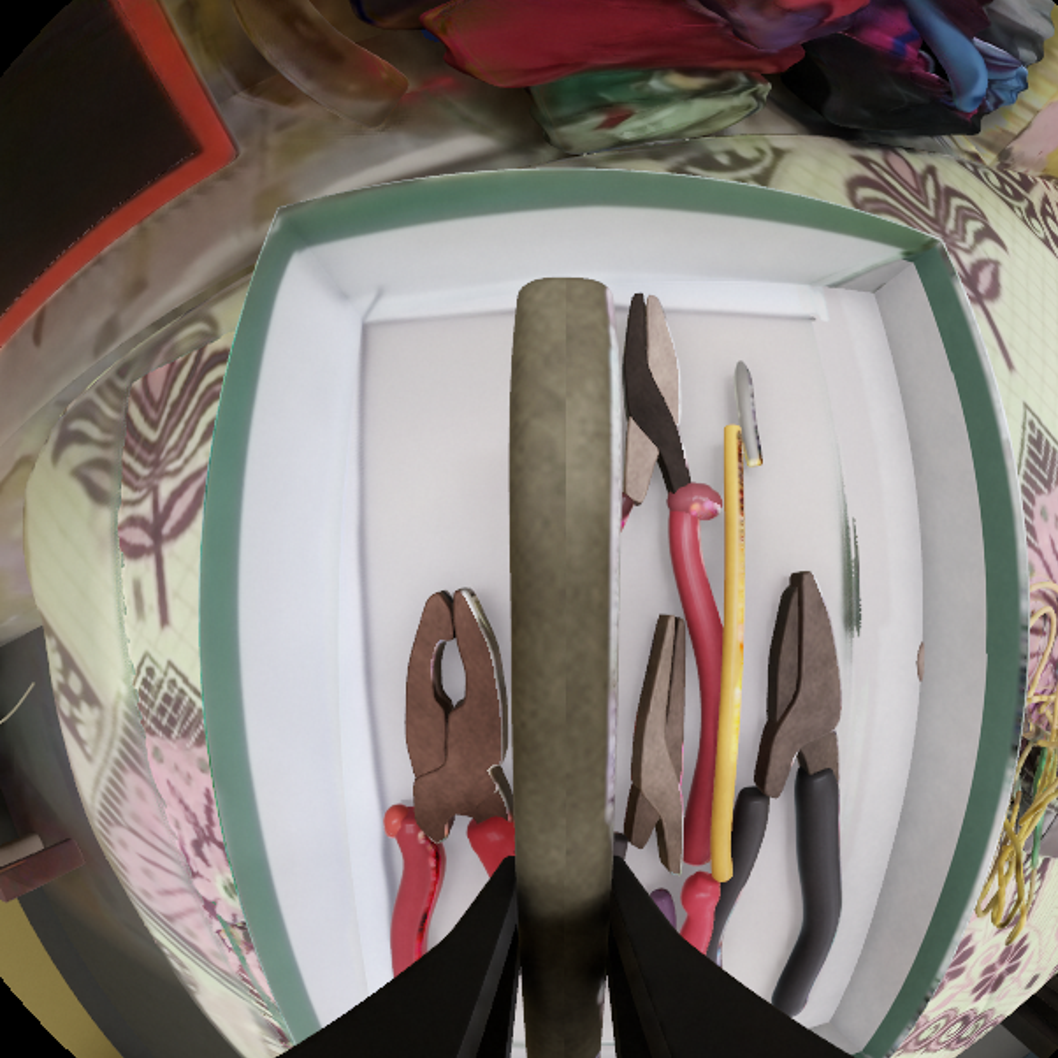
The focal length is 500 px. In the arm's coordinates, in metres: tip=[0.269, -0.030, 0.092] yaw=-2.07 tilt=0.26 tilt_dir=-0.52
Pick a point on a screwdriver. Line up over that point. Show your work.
Screwdriver: pixel (705, 890)
Going straight down, the gripper lands at: (562, 784)
Gap right in the image: about 0.047 m
Gap up in the image: about -0.037 m
Image right, in the arm's axes = (cos(yaw), sin(yaw)) = (cos(-2.07), sin(-2.07)) = (-0.479, -0.878)
Image up, in the arm's axes = (-sin(yaw), cos(yaw)) = (0.878, -0.479)
Move = gap right * image right + gap up * image up = 0.047 * (-0.479, -0.878) + (-0.037) * (0.878, -0.479) = (-0.055, -0.024) m
New position = tip + move = (0.269, -0.030) + (-0.055, -0.024) = (0.214, -0.054) m
Length of the move = sqrt((-0.055)^2 + (-0.024)^2) = 0.060 m
Lined up before the move (within 0.02 m)? 0.060 >= 0.02, so no
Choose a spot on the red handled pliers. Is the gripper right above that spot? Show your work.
Red handled pliers: pixel (475, 731)
Going straight down, the gripper lands at: (562, 784)
Gap right in the image: about -0.024 m
Gap up in the image: about 0.020 m
Image right, in the arm's axes = (cos(yaw), sin(yaw)) = (cos(-2.07), sin(-2.07)) = (-0.479, -0.878)
Image up, in the arm's axes = (-sin(yaw), cos(yaw)) = (0.878, -0.479)
Move = gap right * image right + gap up * image up = -0.024 * (-0.479, -0.878) + 0.020 * (0.878, -0.479) = (0.029, 0.011) m
New position = tip + move = (0.269, -0.030) + (0.029, 0.011) = (0.298, -0.019) m
Length of the move = sqrt(0.029^2 + 0.011^2) = 0.031 m
Lined up (within 0.02 m)? 0.031 >= 0.02, so no
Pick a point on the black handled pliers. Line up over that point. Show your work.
Black handled pliers: pixel (802, 666)
Going straight down, the gripper lands at: (562, 784)
Gap right in the image: about 0.076 m
Gap up in the image: about 0.036 m
Image right, in the arm's axes = (cos(yaw), sin(yaw)) = (cos(-2.07), sin(-2.07)) = (-0.479, -0.878)
Image up, in the arm's axes = (-sin(yaw), cos(yaw)) = (0.878, -0.479)
Move = gap right * image right + gap up * image up = 0.076 * (-0.479, -0.878) + 0.036 * (0.878, -0.479) = (-0.005, -0.084) m
New position = tip + move = (0.269, -0.030) + (-0.005, -0.084) = (0.264, -0.114) m
Length of the move = sqrt((-0.005)^2 + (-0.084)^2) = 0.084 m
Lined up before the move (within 0.02 m)? 0.084 >= 0.02, so no
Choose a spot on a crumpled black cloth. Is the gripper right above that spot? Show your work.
Crumpled black cloth: pixel (847, 90)
Going straight down, the gripper lands at: (562, 784)
Gap right in the image: about 0.153 m
Gap up in the image: about 0.313 m
Image right, in the arm's axes = (cos(yaw), sin(yaw)) = (cos(-2.07), sin(-2.07)) = (-0.479, -0.878)
Image up, in the arm's axes = (-sin(yaw), cos(yaw)) = (0.878, -0.479)
Move = gap right * image right + gap up * image up = 0.153 * (-0.479, -0.878) + 0.313 * (0.878, -0.479) = (0.202, -0.284) m
New position = tip + move = (0.269, -0.030) + (0.202, -0.284) = (0.471, -0.314) m
Length of the move = sqrt(0.202^2 + (-0.284)^2) = 0.349 m
Lined up (within 0.02 m)? 0.349 >= 0.02, so no
